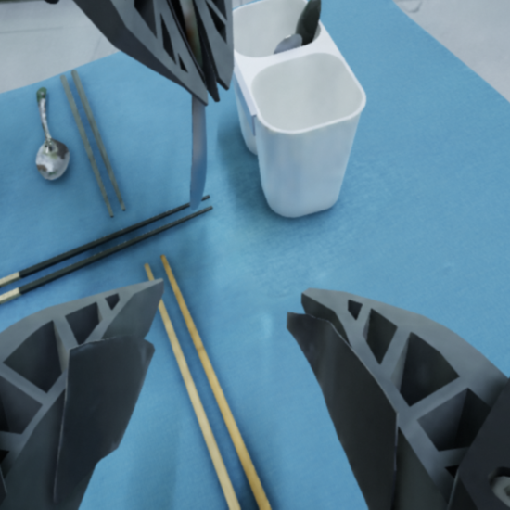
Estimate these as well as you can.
[INFO] gripper-frame in-plane gripper move to the white double utensil holder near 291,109 (inches): right: 1.9; up: 1.7
[INFO] gripper tip distance to the pale wooden chopstick near 230,490 (inches): 8.6
[INFO] tool-frame move to the tan wooden chopstick near 238,443 (inches): right: 0.2; down: 7.1; forward: 4.5
[INFO] TCP approach offset of the black chopstick near 19,275 (inches): 9.3
